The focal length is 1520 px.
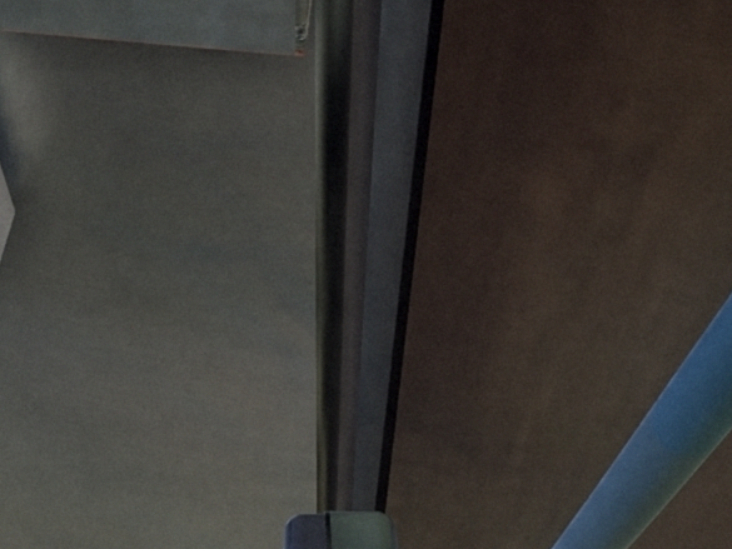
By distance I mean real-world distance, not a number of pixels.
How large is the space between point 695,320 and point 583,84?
0.183 feet

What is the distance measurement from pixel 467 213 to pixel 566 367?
4.5 cm

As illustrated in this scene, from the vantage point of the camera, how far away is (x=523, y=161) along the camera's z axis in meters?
0.193

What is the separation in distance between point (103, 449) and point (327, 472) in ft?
0.135

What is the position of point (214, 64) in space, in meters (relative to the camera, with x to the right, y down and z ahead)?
(-0.016, -0.023, 0.165)

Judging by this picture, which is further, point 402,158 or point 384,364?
point 384,364

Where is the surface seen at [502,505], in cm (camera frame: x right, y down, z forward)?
(2.7, 4.5, 29.6)

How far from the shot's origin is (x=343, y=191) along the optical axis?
18.7cm

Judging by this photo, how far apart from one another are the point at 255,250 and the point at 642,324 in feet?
0.200

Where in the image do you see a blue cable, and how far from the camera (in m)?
(698,395), 0.166 m

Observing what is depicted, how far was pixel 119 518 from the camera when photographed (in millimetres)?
306

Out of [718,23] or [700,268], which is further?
[700,268]

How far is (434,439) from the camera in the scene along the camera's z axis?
0.273 m

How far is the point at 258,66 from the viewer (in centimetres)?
16.4

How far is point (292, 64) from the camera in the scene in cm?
16.3

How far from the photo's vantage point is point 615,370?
238 millimetres

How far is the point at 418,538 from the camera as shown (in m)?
0.320

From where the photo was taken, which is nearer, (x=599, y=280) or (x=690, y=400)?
(x=690, y=400)
